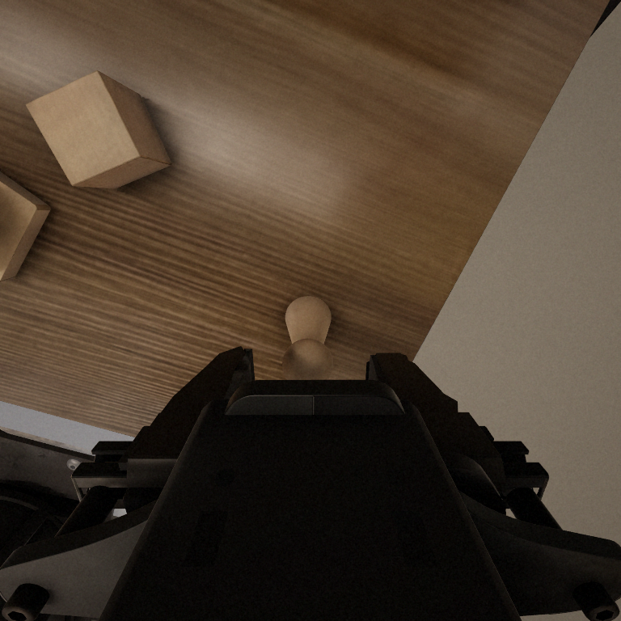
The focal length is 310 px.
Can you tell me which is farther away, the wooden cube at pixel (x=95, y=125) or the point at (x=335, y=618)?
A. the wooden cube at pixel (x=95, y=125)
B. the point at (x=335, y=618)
A
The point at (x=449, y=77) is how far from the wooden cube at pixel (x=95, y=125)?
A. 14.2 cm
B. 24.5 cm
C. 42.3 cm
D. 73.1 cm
A
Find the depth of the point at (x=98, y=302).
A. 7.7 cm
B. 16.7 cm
B
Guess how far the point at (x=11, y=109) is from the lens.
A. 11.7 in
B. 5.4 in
B
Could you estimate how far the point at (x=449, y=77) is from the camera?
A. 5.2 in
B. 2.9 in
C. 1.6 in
A
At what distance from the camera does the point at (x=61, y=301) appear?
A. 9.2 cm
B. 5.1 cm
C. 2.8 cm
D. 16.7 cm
D
